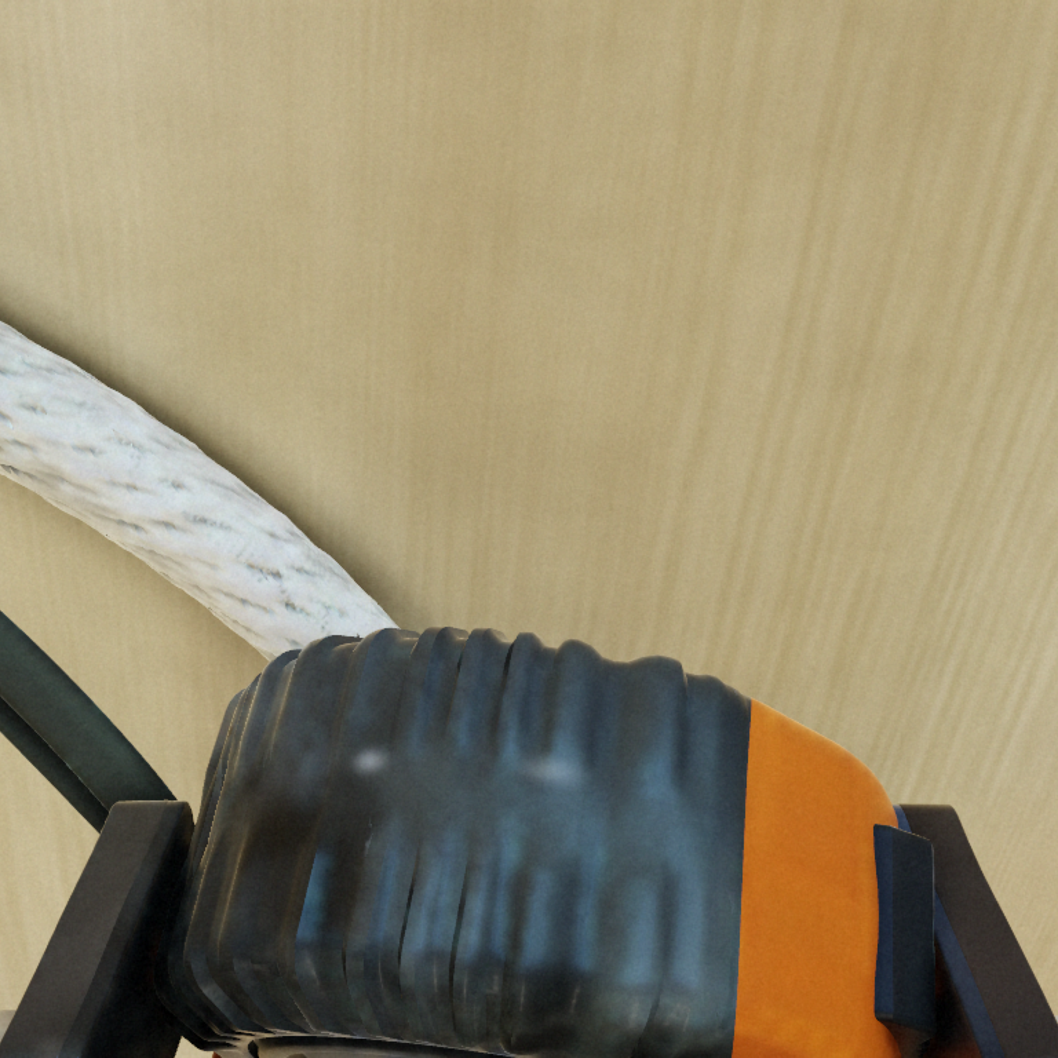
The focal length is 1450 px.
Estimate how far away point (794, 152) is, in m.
0.200
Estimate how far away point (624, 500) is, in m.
0.233
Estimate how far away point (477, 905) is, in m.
0.110
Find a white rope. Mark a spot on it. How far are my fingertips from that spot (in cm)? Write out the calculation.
Where the fingertips would meet: pixel (535, 823), depth: about 15.6 cm
White rope: pixel (61, 412), depth: about 19.3 cm
Forward = object depth - fingertip depth = 19.3 - 15.6 = 3.7 cm
Right of the fingertips: about -6.3 cm
Down from the fingertips: about -4.7 cm
Straight-line distance = sqrt(forward^2 + right^2 + down^2) = sqrt(3.7^2 + (-6.3)^2 + (-4.7)^2) = 8.7 cm
